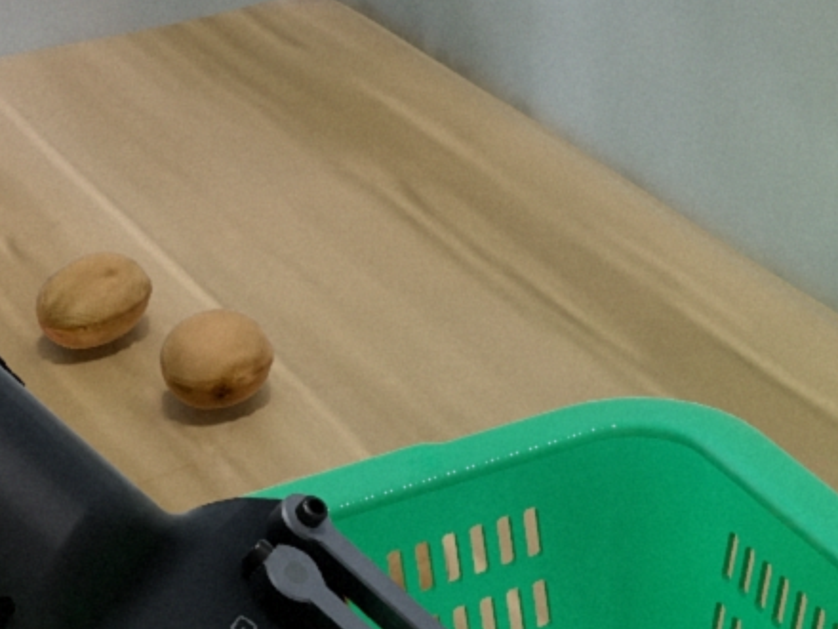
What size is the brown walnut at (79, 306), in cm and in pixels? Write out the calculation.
Actual size ≈ 3.9 cm
Edges: (40, 326), (146, 273)
Size in pixels = √((146 - 40)² + (326 - 273)²) = 119 px
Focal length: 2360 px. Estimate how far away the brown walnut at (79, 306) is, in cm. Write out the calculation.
Depth = focal length · actual size / size in pixels = 2360 · 3.9 / 119 = 77.3 cm
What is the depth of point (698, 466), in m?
0.532
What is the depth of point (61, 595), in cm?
36.8
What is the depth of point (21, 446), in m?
0.374
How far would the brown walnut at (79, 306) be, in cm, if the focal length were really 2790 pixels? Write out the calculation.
Depth = focal length · actual size / size in pixels = 2790 · 3.9 / 119 = 91.4 cm
